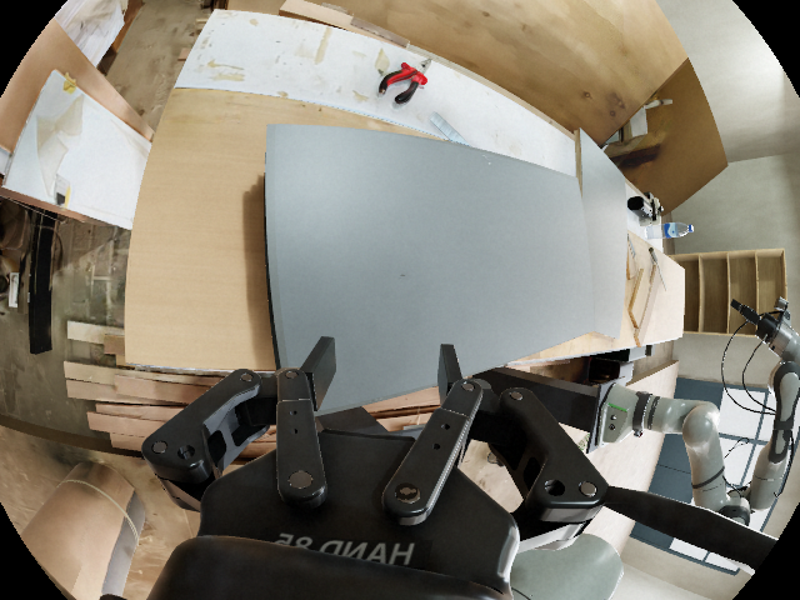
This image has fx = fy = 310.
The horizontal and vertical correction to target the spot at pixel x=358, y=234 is 5.0 centimetres left and 4.2 centimetres up.
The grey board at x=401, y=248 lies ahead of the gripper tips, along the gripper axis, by 21.6 centimetres.
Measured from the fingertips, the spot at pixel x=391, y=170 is 27.0 centimetres away.
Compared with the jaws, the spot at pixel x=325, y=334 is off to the left.
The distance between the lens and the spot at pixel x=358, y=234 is 33.6 centimetres.
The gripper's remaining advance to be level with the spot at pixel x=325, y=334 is 14.0 centimetres.
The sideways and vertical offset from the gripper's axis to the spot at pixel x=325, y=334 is 7.9 centimetres left and 5.5 centimetres down.
